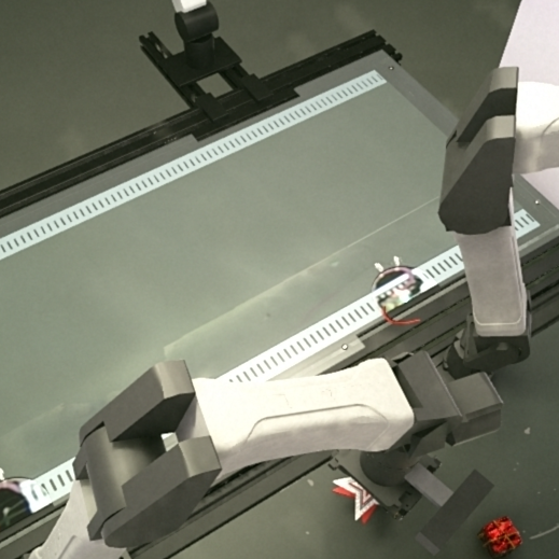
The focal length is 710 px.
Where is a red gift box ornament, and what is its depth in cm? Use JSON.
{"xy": [506, 537], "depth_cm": 81.6}
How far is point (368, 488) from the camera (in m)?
0.739
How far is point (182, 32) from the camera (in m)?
1.210
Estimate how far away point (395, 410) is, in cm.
56.4
